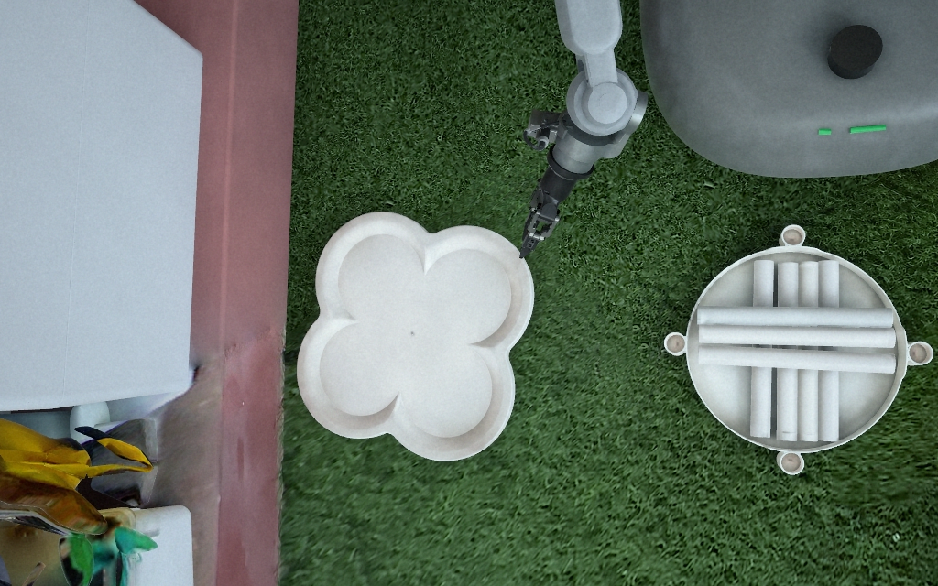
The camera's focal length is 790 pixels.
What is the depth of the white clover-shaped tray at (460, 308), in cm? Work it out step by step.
Actual size ~ 37.0 cm
Edge pixels: (394, 436), (435, 232)
Size in the image = sqrt((435 - 394)**2 + (436 - 232)**2) = 208 px
Depth = focal length * actual size / size in the image = 790 * 37.0 / 208 = 140.5 cm
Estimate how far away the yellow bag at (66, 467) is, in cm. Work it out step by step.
Actual size ~ 13.5 cm
Edge pixels: (48, 514), (83, 425)
Size in the image = sqrt((83 - 48)**2 + (514 - 425)**2) = 96 px
Depth = focal length * actual size / size in the image = 790 * 13.5 / 96 = 111.1 cm
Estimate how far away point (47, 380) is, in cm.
104.4
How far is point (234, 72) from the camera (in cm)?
136.8
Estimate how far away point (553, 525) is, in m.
1.335
